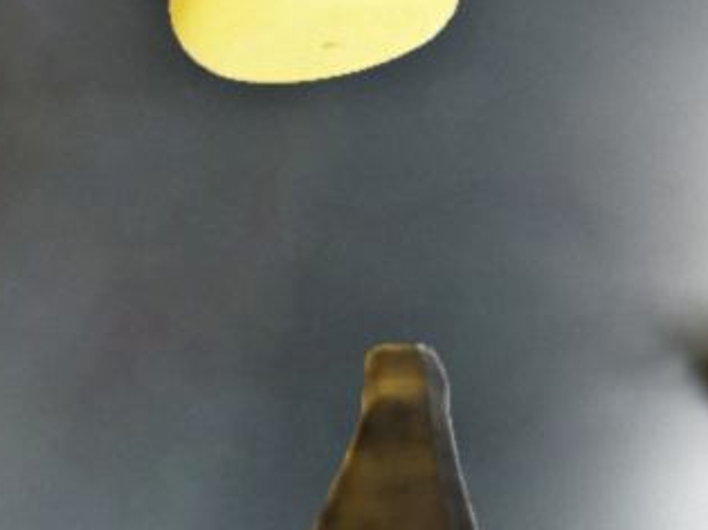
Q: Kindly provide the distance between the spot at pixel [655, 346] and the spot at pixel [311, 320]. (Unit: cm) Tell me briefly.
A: Around 7.3 cm.
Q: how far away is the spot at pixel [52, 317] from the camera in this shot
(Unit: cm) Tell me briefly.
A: 24.6 cm.
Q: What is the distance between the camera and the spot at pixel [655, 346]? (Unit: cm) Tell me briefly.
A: Roughly 25.0 cm from the viewpoint.
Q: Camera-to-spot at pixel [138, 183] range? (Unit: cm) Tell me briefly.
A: 23.1 cm.
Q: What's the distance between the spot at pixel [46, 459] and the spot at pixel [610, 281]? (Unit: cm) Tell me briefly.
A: It comes to 13.1 cm.
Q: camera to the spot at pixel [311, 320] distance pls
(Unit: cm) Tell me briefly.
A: 24.6 cm.
